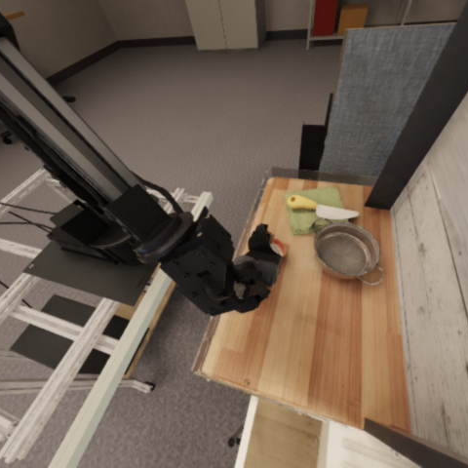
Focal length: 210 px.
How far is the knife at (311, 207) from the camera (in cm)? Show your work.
Physical span ≈ 12.4 cm
Edges: (286, 200), (351, 218)
Span in pixels = sqrt((351 - 286)^2 + (218 - 200)^2) = 67 px
Depth = focal length * physical span / span in pixels = 210 * 12.4 / 67 = 38.9 cm
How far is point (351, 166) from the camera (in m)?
0.43
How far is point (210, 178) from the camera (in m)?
1.43
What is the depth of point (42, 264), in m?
0.40
